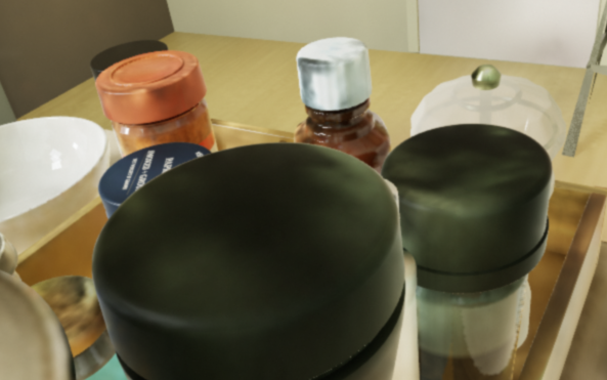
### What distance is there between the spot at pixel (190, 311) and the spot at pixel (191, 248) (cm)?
1.3 centimetres.

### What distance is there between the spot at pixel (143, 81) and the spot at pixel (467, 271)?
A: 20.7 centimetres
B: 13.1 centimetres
A

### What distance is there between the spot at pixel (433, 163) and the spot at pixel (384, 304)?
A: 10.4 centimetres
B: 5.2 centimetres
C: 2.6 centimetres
A

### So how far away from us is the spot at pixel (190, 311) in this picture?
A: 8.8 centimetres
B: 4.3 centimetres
A

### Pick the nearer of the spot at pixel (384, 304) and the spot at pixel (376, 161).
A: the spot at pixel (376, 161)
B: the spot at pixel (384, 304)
B

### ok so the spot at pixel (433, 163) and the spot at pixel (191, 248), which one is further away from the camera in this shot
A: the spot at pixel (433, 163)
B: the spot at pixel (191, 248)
A

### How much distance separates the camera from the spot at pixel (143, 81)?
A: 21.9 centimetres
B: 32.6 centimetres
B

